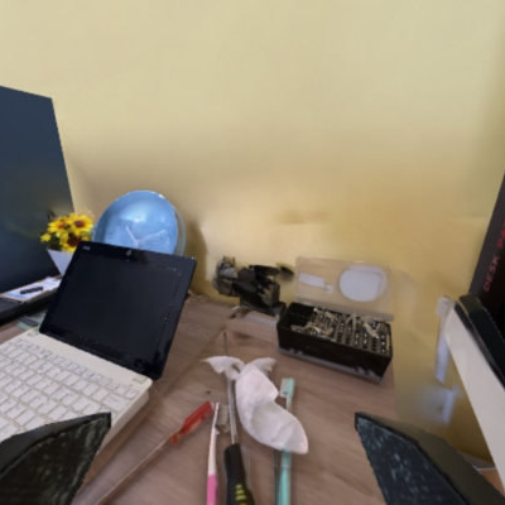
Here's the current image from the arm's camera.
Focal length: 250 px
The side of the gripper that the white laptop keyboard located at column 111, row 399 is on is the left.
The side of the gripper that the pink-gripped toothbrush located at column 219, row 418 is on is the left.
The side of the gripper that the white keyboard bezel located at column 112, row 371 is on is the left.
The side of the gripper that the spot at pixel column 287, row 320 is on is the right.
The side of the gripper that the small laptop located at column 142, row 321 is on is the left.
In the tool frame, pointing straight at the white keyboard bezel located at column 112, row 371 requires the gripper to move down.
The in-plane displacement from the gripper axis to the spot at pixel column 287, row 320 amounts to 7.0 cm right and 6.0 cm down.
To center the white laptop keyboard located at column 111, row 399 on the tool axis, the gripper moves 15.1 cm left and 11.1 cm down.
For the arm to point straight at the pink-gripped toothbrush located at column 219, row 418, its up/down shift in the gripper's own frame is 12.7 cm down.
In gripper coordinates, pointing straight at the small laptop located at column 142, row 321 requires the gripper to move down.
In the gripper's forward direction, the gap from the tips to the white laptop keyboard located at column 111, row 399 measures 19.8 cm.
